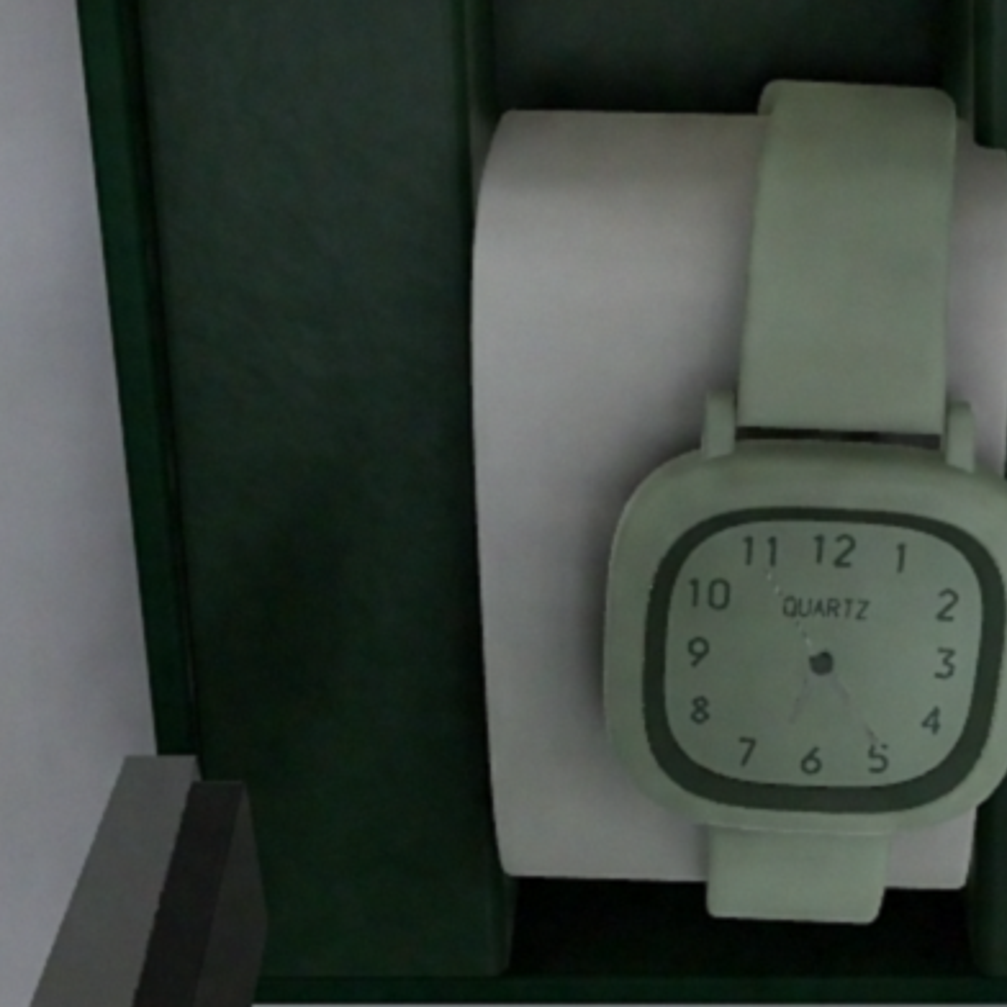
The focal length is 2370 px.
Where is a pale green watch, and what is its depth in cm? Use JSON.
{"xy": [902, 656], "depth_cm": 18.8}
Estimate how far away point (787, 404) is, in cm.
18.1
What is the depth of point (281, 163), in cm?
19.5
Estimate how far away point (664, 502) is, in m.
0.182
